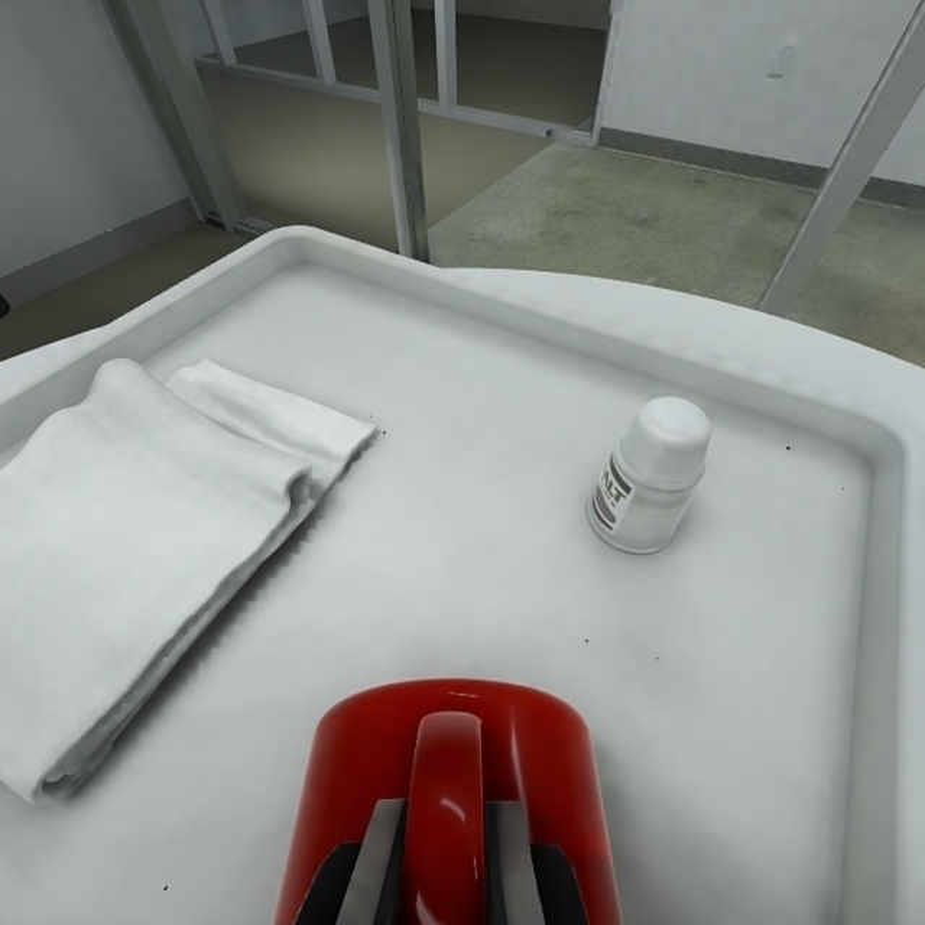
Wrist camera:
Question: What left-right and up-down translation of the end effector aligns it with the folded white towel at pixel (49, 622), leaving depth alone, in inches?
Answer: left by 6.3 inches and up by 0.9 inches

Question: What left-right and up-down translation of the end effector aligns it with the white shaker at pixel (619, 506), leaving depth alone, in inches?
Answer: right by 2.7 inches and up by 2.6 inches

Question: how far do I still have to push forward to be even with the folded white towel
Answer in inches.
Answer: 3.7 inches

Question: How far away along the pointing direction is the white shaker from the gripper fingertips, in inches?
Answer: 4.5 inches

